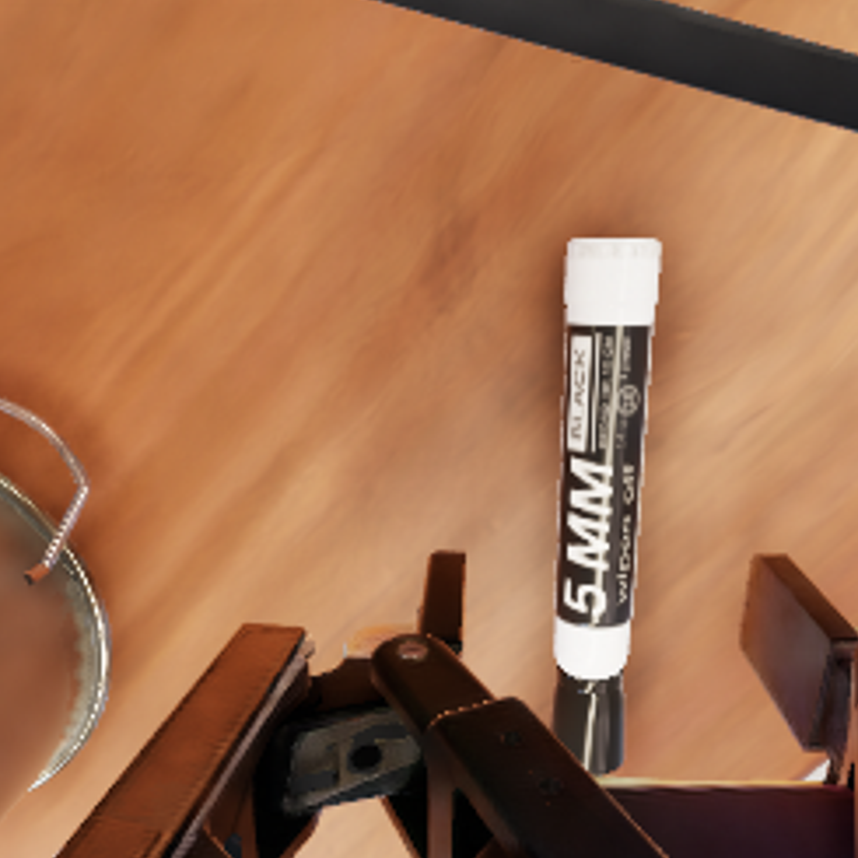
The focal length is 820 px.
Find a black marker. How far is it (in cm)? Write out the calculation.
Location: (607, 278)
Edge pixels: (560, 454), (644, 460)
Span in pixels = √((644 − 560)² + (460 − 454)²) = 84 px
Physical span ≈ 1.7 cm
Distance = focal length × physical span ÷ span in pixels = 820 × 1.7 ÷ 84 = 16.6 cm
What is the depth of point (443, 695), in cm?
11.1
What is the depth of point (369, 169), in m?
0.166
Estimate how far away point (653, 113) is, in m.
0.163
